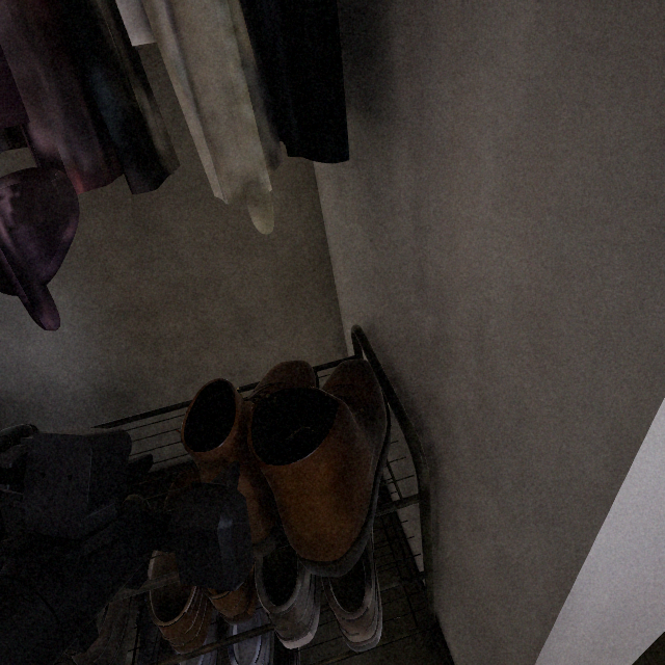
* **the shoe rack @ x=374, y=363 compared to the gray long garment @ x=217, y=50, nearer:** The gray long garment.
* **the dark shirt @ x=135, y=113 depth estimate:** 311 mm.
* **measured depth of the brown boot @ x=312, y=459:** 318 mm.
